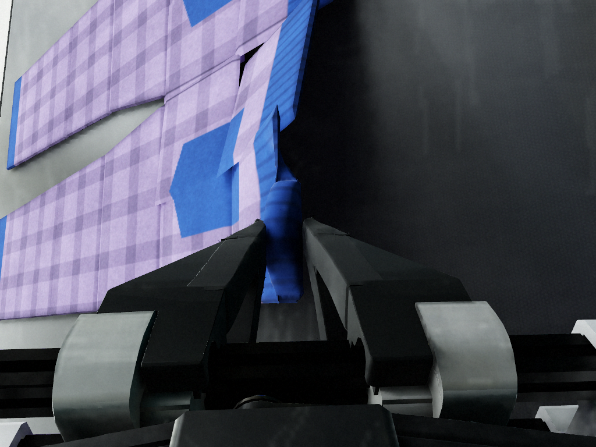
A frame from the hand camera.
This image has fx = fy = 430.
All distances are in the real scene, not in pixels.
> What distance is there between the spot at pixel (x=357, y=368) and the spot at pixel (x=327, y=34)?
approx 212 millimeters
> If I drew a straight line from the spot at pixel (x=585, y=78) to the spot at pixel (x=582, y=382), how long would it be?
~124 millimeters
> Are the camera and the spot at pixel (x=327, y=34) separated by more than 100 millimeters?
Yes
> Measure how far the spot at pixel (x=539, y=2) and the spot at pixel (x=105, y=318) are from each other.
Roughly 199 millimeters.
